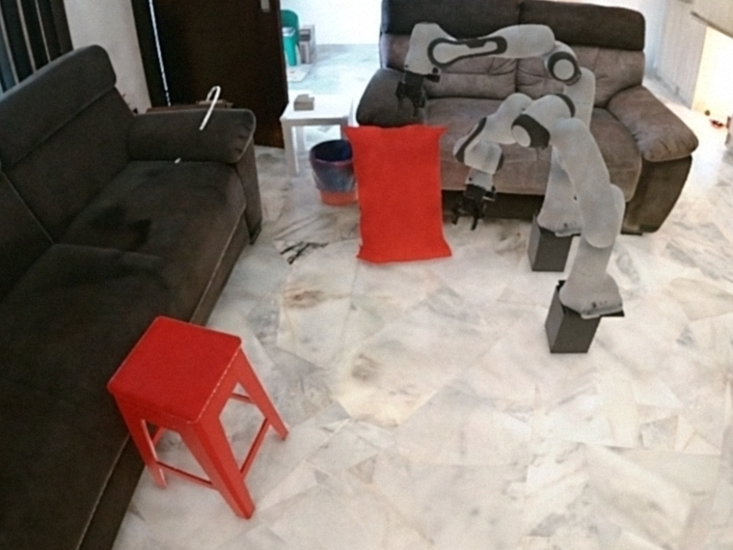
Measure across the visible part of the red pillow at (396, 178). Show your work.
Actual span ≈ 53.4 cm
Edge pixels: (395, 128), (400, 262)
Apparent span = sqrt((400 - 395)^2 + (262 - 128)^2) = 134 px
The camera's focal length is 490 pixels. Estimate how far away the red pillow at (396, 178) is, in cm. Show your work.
Depth = focal length * actual span / apparent span = 490 * 53.4 / 134 = 195.3 cm
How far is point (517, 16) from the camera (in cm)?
218.1
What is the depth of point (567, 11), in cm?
210.0
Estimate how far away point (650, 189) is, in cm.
191.7
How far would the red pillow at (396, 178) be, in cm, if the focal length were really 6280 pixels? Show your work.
Depth = focal length * actual span / apparent span = 6280 * 53.4 / 134 = 2502.6 cm
